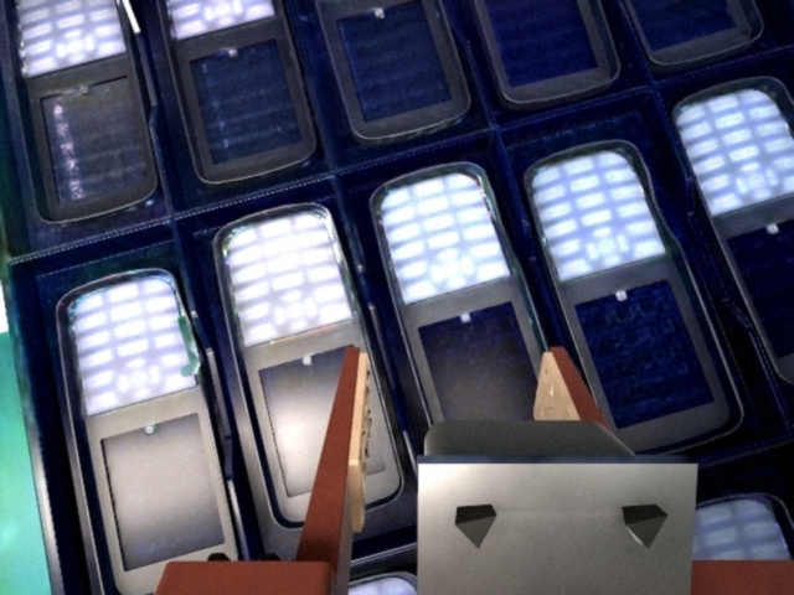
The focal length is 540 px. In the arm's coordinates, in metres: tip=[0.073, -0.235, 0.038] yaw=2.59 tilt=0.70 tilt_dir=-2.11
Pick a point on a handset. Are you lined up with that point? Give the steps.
Handset: pixel (77, 42)
Spot straight below the gripper: (438, 386)
Gap right in the picture ~ -0.154 m
Gap up in the picture ~ 0.147 m
Picture right, in the arm's axes = (cos(yaw), sin(yaw)) = (cos(2.59), sin(2.59)) = (-0.852, 0.524)
Picture up, in the arm's axes = (-sin(yaw), cos(yaw)) = (-0.524, -0.852)
Move = gap right * picture right + gap up * picture up = -0.154 * (-0.852, 0.524) + 0.147 * (-0.524, -0.852) = (0.054, -0.206) m
Goal = tip + move = (0.073, -0.235) + (0.054, -0.206) = (0.127, -0.441) m
Length of the move = sqrt(0.054**2 + (-0.206)**2) = 0.213 m
Lined up (within 0.02 m)? 0.213 >= 0.02, so no
